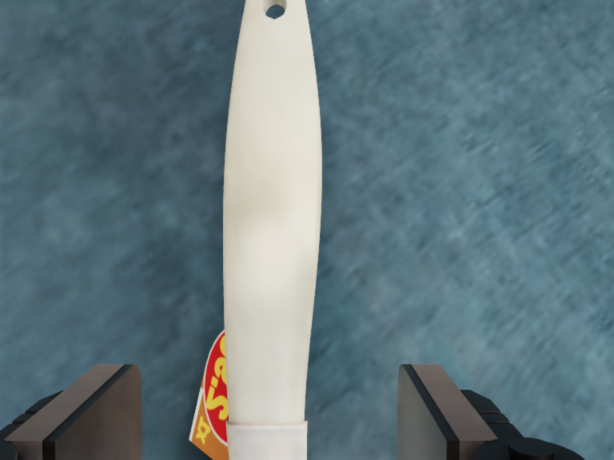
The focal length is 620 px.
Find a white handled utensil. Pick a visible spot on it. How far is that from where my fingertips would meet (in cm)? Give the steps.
Where the fingertips would meet: at (267, 425), depth ≈ 11.0 cm
White handled utensil: at (245, 404), depth ≈ 13.3 cm
Ahead = object depth - fingertip depth = 13.3 - 11.0 = 2.3 cm
Right of the fingertips ≈ -0.6 cm
Down from the fingertips ≈ 0.3 cm
Distance = √(ahead² + right² + down²) = √(2.3² + (-0.6)² + 0.3²) = 2.4 cm
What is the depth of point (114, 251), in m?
0.189
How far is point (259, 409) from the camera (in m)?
0.132
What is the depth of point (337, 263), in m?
0.188
